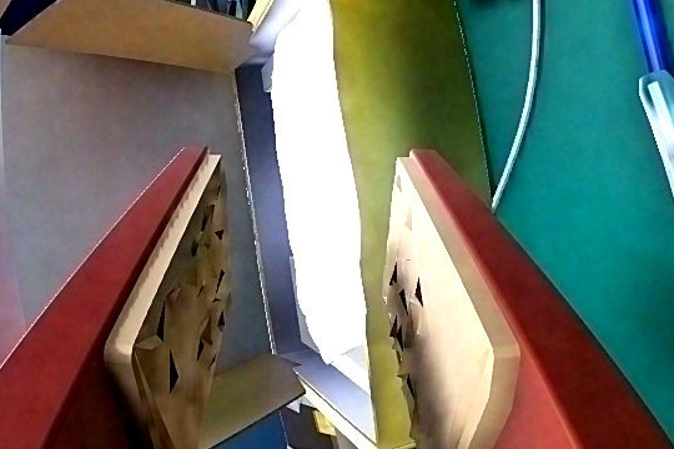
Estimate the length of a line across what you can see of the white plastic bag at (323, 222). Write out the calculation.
Real size ≈ 13.8 cm
Edges: (295, 17), (342, 359)
Size in pixels = √((342 - 295)² + (359 - 17)²) = 345 px
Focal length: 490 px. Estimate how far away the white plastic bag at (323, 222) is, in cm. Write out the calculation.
Distance from the camera = focal length · real size / size in pixels = 490 · 13.8 / 345 = 19.6 cm
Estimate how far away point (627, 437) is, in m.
0.020
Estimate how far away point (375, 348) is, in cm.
17.0
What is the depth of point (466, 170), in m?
0.183
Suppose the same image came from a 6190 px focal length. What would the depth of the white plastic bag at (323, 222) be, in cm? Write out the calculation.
Distance from the camera = focal length · real size / size in pixels = 6190 · 13.8 / 345 = 247.6 cm
